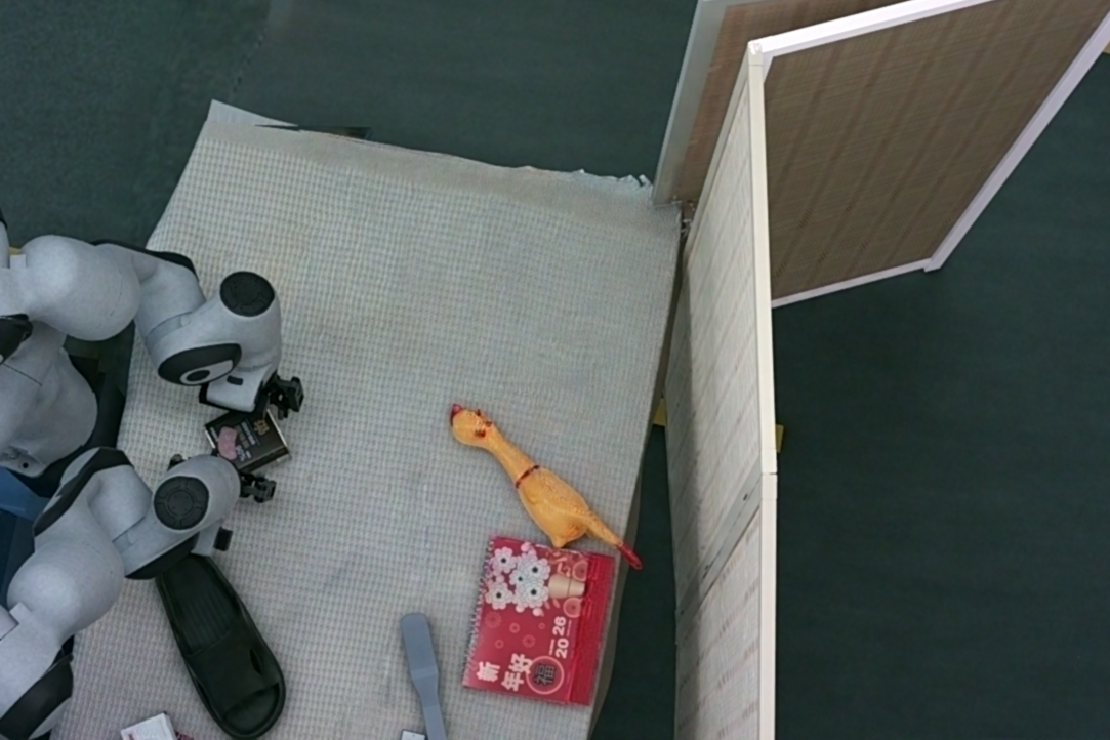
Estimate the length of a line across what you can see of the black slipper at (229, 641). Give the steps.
Physical size ≈ 11.0 cm
Endpoints: (186, 667), (256, 626)
Size in pixels = sqrt((256 - 186)^2 + (667 - 626)^2) = 81 px
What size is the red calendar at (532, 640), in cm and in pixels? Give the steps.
Physical size ≈ 21.0 cm
Endpoints: (523, 695), (550, 546)
Size in pixels = sqrt((550 - 523)^2 + (695 - 546)^2) = 151 px
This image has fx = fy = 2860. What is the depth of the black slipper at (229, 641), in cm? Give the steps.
Depth = focal length * physical size / size in pixels = 2860 * 11.0 / 81 = 388.4 cm
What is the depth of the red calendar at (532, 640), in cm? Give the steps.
Depth = focal length * physical size / size in pixels = 2860 * 21.0 / 151 = 397.7 cm
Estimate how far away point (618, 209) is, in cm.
412.2
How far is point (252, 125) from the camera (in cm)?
412.7
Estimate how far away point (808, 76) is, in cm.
331.5
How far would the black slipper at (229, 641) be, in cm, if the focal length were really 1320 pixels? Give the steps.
Depth = focal length * physical size / size in pixels = 1320 * 11.0 / 81 = 179.3 cm
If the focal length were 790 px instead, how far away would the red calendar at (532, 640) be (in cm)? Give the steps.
Depth = focal length * physical size / size in pixels = 790 * 21.0 / 151 = 109.9 cm
